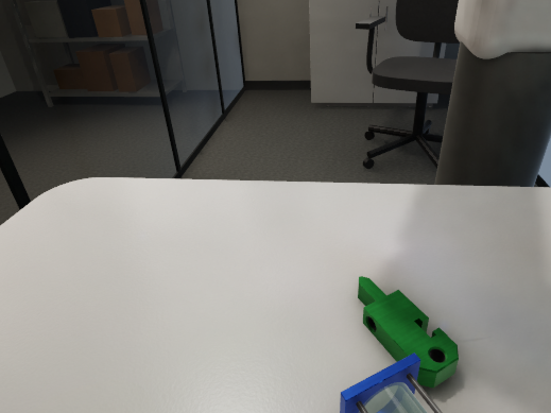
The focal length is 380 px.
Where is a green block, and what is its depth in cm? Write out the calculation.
Position in the image: (403, 322)
Opposite edges: (385, 348), (421, 310)
Size in pixels = sqrt((421 - 385)**2 + (348 - 310)**2) = 52 px
Real size ~ 3.6 cm
Distance from the camera = focal length * real size / size in pixels = 380 * 3.6 / 52 = 26.3 cm
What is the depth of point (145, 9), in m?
1.609
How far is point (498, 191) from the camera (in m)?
0.416
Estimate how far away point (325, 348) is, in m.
0.257
